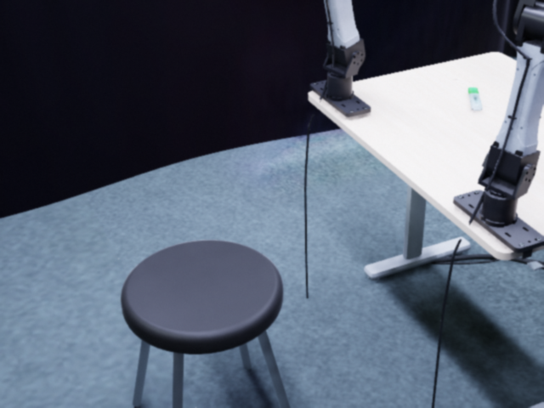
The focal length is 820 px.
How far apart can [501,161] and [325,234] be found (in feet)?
3.903

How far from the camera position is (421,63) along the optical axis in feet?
10.612

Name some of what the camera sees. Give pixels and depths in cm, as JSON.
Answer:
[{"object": "stool", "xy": [157, 307], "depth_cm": 166.5}]

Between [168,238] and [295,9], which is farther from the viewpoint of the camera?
[295,9]

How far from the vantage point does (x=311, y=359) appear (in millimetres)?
2144

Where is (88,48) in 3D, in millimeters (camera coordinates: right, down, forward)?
(-594, -505, 2660)

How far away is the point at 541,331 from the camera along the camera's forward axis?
2209 mm

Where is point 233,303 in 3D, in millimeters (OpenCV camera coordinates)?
(-79, 201, 1669)

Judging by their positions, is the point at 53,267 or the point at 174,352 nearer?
the point at 174,352

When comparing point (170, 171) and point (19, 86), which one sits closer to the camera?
point (19, 86)

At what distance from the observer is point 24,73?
2.572 meters

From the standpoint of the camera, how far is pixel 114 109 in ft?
9.232

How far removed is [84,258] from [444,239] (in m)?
1.128

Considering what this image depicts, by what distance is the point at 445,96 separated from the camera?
2053 mm

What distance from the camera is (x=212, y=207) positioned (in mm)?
2785

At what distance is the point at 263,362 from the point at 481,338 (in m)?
0.586

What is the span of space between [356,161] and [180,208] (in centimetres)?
68.8

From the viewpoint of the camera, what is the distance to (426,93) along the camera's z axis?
6.803 ft
